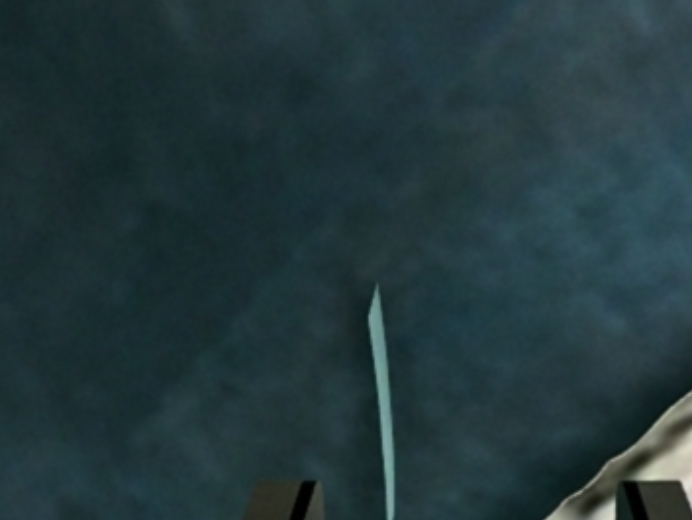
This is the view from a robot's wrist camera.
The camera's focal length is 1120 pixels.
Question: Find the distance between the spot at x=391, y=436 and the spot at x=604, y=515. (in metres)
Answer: About 0.043 m.

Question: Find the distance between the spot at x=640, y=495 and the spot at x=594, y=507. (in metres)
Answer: About 0.088 m.

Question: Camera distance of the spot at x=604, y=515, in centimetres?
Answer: 20.3 cm or so.

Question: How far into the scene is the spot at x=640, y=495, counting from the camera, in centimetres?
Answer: Roughly 11.9 cm.

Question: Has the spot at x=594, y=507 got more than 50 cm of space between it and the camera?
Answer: no

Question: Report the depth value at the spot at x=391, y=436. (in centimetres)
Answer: Its depth is about 21.4 cm.

